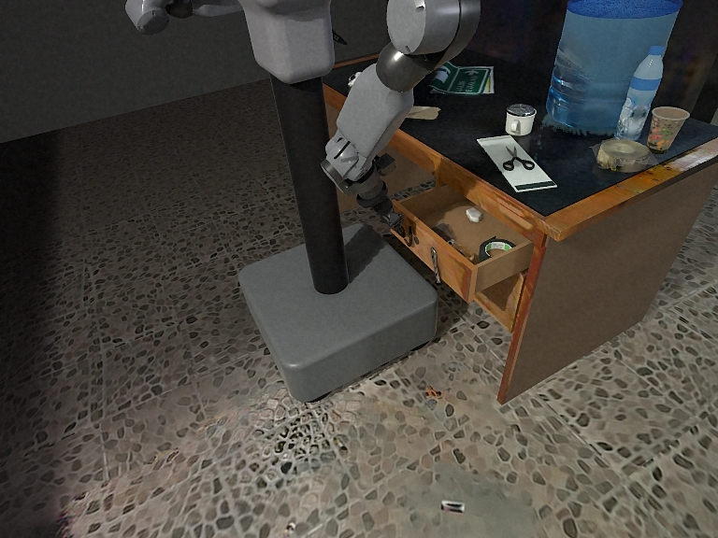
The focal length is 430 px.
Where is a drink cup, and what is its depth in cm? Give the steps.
Pixel: (667, 117)
Edges: (651, 121), (675, 136)
Span in the image = √((675 − 651)² + (136 − 121)²) = 28 px
Actual span ≈ 6.8 cm
Distance from the camera = focal length × actual span / span in the image = 430 × 6.8 / 28 = 104.4 cm
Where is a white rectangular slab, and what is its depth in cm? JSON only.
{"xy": [539, 180], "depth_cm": 104.8}
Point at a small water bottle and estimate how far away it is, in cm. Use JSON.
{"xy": [648, 87], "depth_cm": 106.5}
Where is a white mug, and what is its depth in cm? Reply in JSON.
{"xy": [519, 123], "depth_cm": 121.7}
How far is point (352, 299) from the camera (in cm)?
148.5
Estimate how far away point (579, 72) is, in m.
1.144
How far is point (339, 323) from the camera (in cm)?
140.6
